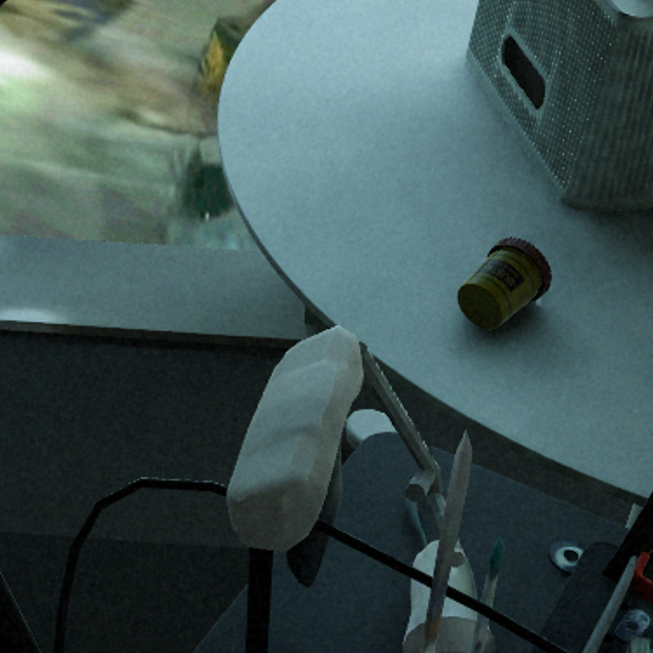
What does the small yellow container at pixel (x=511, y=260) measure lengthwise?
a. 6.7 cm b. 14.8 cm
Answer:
a. 6.7 cm
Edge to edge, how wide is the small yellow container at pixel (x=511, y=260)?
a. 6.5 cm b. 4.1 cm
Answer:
b. 4.1 cm
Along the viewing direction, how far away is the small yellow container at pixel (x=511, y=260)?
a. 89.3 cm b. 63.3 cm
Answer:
a. 89.3 cm
